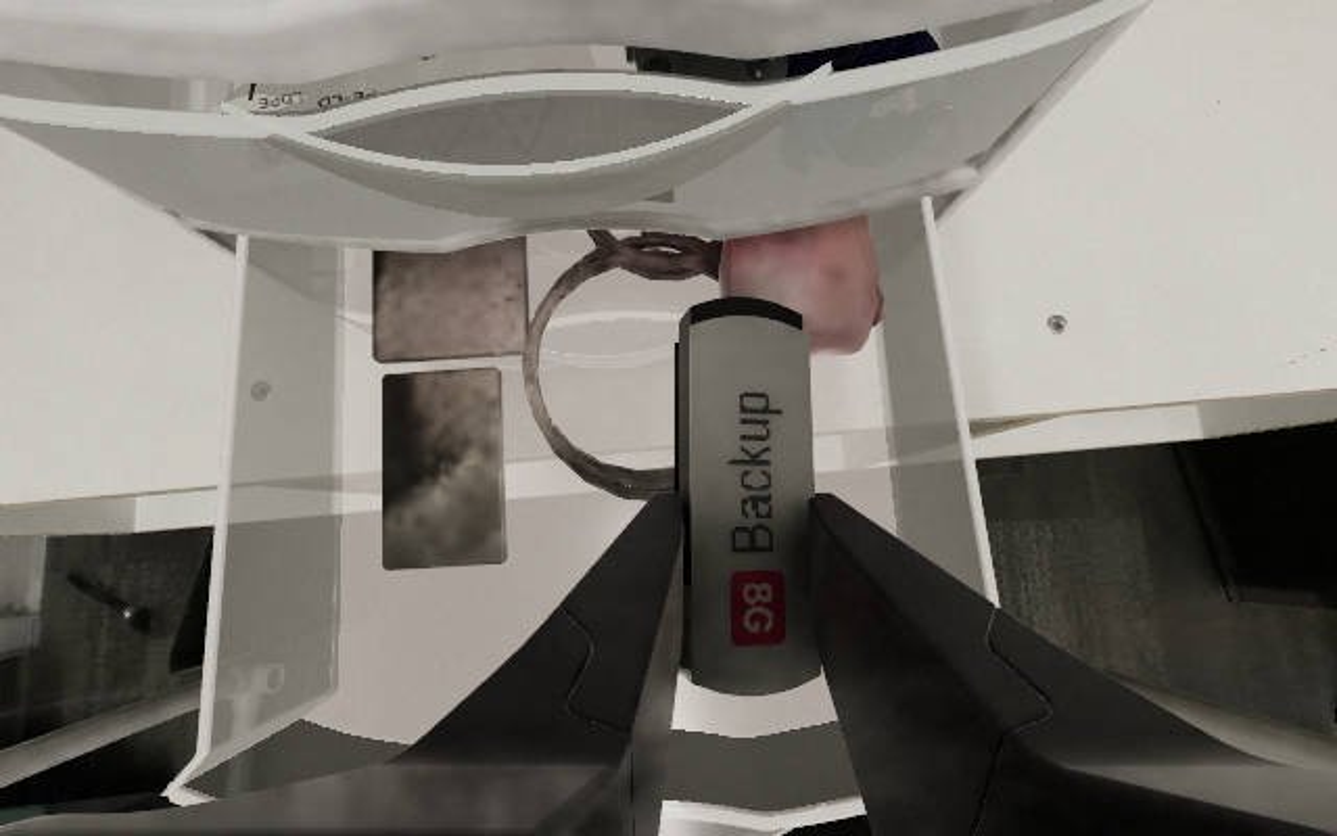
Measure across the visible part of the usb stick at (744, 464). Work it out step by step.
Physical span ≈ 5.7 cm
Edge pixels: (741, 296), (750, 695)
Span in pixels = sqrt((750 - 741)^2 + (695 - 296)^2) = 399 px
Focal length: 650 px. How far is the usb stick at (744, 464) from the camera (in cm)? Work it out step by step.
Distance from the camera = focal length * physical span / span in pixels = 650 * 5.7 / 399 = 9.3 cm
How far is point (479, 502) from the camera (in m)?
0.17
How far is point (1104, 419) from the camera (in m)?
0.54
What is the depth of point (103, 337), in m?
0.25
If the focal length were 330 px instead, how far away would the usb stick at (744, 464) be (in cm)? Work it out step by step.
Distance from the camera = focal length * physical span / span in pixels = 330 * 5.7 / 399 = 4.7 cm
